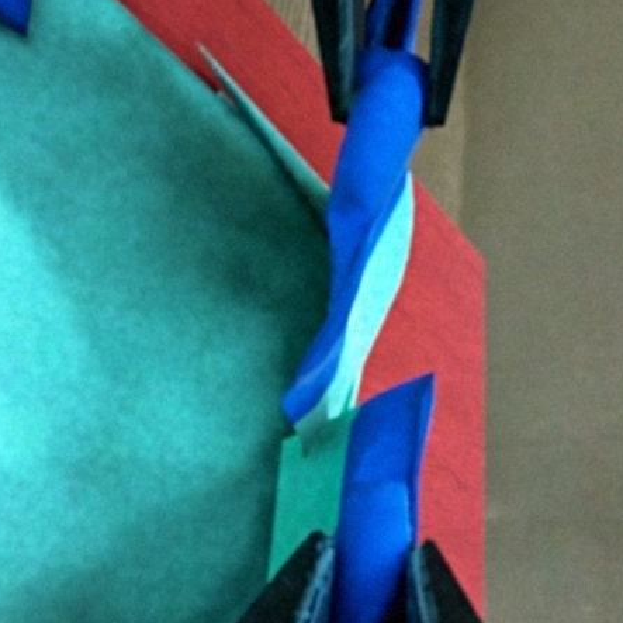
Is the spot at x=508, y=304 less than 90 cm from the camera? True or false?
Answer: true
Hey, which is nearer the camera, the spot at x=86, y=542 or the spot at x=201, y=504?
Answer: the spot at x=86, y=542
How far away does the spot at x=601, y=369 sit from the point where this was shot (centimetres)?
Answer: 49.1 cm
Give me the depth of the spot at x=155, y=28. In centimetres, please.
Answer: 23.6 cm
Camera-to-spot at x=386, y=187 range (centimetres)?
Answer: 12.2 cm
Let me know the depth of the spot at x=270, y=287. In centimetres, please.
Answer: 24.7 cm
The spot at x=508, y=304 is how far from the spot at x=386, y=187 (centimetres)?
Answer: 49.6 cm
